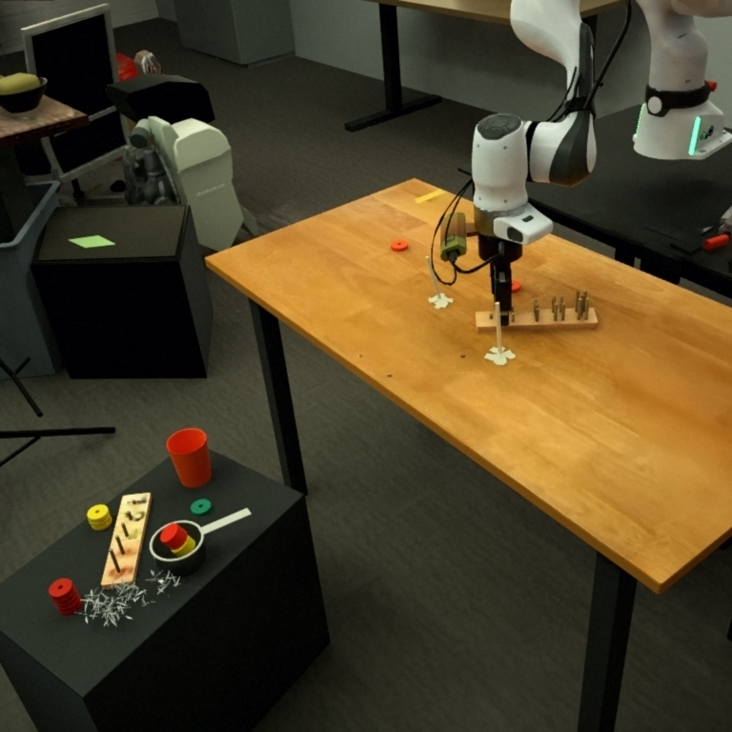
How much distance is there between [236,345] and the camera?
276.4 centimetres

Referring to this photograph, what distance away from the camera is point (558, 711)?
1.582 meters

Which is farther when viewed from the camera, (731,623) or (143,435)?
(143,435)

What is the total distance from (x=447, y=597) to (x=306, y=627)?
35.0 centimetres

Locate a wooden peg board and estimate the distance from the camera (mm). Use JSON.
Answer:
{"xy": [551, 319], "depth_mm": 1452}

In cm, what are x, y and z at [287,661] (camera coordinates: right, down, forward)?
(-15.7, 59.0, 163.1)

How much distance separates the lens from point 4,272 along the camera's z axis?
2.449 metres

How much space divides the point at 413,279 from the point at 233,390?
1074mm

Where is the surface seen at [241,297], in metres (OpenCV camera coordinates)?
(-0.460, -0.252, 3.031)

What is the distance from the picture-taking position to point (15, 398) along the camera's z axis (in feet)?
8.579

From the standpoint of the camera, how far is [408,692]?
5.391ft

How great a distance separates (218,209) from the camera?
3117 mm

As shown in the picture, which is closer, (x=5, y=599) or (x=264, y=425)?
(x=5, y=599)

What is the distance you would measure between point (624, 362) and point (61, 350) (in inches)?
73.94

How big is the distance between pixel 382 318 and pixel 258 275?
0.329 metres

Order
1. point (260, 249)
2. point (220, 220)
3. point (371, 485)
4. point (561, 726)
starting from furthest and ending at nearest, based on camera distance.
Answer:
point (220, 220), point (371, 485), point (260, 249), point (561, 726)

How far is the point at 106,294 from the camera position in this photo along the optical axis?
2.464m

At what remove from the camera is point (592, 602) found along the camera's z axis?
1193 mm
